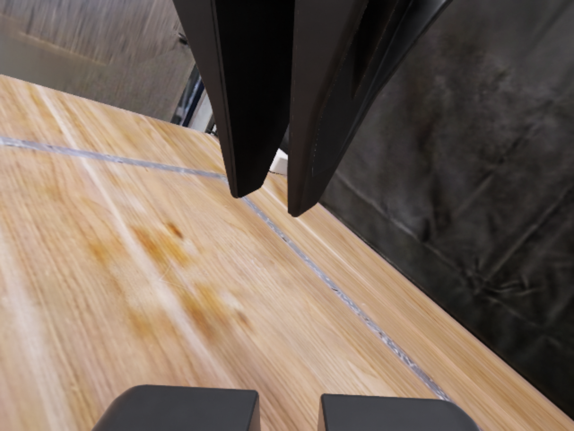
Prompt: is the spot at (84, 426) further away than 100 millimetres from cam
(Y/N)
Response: Y

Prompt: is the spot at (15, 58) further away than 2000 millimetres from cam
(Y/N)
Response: N

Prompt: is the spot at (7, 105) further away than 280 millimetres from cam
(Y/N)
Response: Y

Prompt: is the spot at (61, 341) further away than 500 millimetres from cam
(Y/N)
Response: N

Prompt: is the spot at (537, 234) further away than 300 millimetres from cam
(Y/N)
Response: Y

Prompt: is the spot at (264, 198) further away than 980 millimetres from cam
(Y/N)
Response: N

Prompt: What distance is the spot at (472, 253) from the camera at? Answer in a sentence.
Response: The spot at (472, 253) sits about 601 millimetres away.

